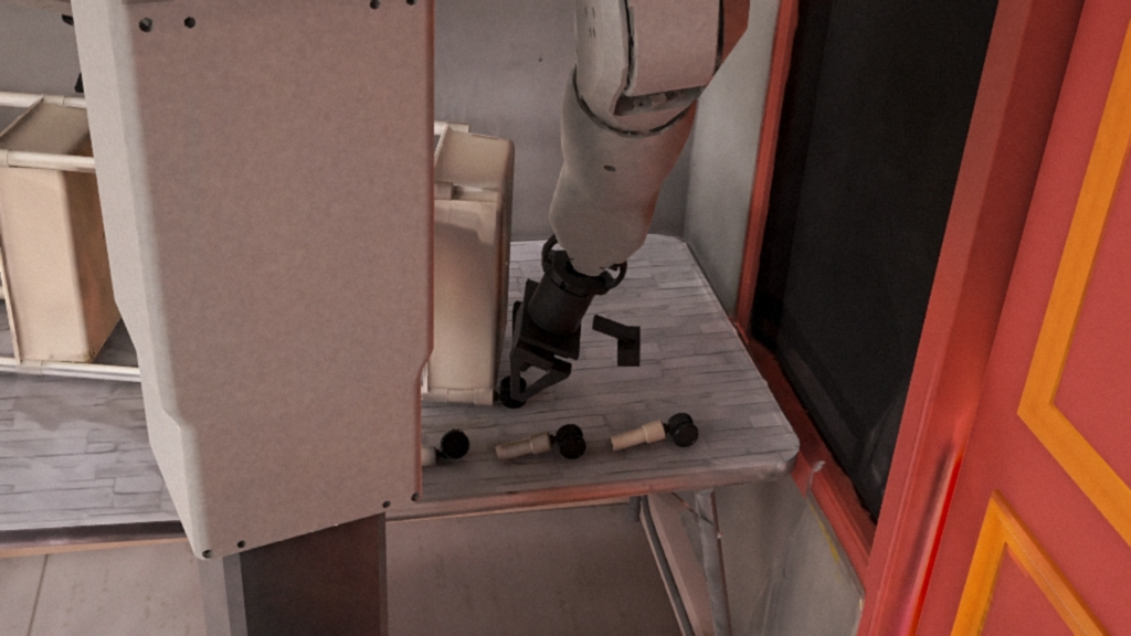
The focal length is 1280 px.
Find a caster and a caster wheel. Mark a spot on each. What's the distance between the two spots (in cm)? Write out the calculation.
Caster: pixel (458, 445), depth ≈ 131.0 cm
Caster wheel: pixel (687, 431), depth ≈ 134.8 cm
Offset in the image plane ≈ 23.8 cm
Depth offset = 134.8 - 131.0 = 3.8 cm
Total distance = √(offset in the image plane² + depth offset²) = √(23.8² + 3.8²) = 24.1 cm
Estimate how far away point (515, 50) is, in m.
1.616
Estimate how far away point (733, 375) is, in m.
1.483
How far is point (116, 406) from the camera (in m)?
1.377
